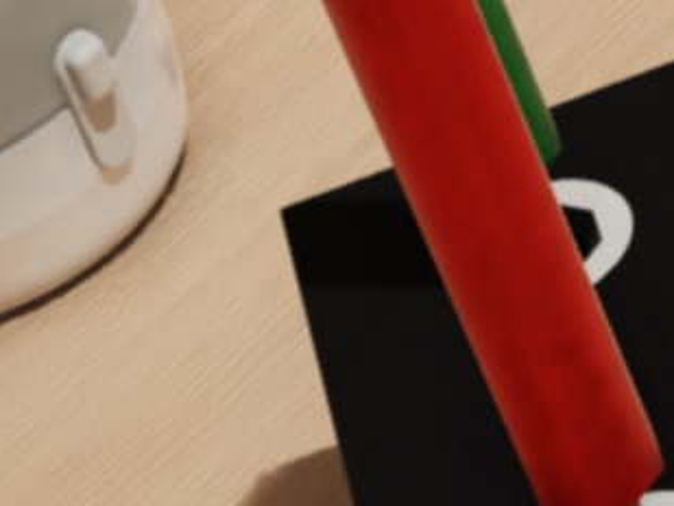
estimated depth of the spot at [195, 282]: 643 millimetres
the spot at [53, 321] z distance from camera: 646 millimetres
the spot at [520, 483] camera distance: 536 millimetres
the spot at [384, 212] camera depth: 576 millimetres
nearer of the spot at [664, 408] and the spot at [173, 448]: the spot at [664, 408]
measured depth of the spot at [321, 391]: 620 millimetres
